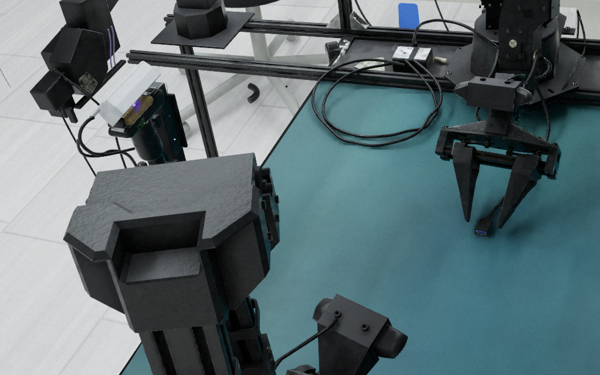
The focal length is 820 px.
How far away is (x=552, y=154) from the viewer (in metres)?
1.014

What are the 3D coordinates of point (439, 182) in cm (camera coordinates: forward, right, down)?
(115.4, 19.6, -0.7)

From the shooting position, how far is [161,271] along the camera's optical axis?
0.395 m

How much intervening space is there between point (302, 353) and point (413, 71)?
621 millimetres

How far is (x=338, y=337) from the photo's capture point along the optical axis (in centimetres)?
70.7

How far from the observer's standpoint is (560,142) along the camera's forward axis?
46.77 inches

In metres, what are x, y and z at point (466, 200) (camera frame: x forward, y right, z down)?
(1.052, 0.213, 0.017)

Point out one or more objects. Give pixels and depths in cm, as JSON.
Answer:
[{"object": "coiled black cable", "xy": [398, 63], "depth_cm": 137.5}]

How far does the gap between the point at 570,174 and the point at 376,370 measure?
42.4cm

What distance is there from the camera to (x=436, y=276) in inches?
39.82

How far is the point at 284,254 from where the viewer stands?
1.079 m

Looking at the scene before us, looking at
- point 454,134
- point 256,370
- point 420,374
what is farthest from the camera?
point 454,134

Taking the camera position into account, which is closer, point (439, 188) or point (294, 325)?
point (294, 325)

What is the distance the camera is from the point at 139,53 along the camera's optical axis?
155.6cm

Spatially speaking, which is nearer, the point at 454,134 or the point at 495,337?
the point at 495,337

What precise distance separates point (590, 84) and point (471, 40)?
22.7cm

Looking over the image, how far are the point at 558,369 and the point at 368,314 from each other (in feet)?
0.947

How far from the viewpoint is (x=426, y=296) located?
987 mm
